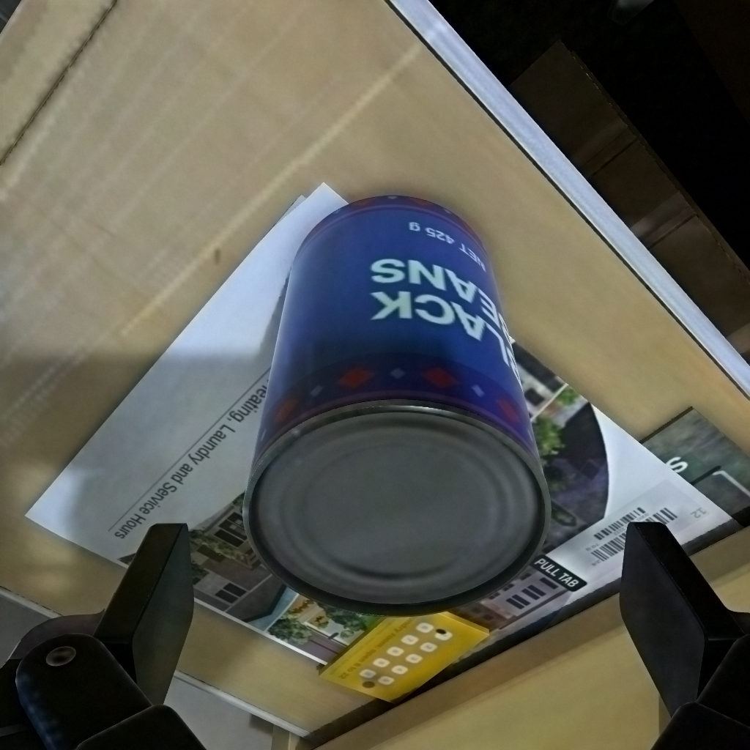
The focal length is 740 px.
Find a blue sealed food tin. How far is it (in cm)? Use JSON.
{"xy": [355, 446], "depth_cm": 16.7}
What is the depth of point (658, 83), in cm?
90.0
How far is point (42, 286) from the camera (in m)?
0.273
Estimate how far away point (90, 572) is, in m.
0.375
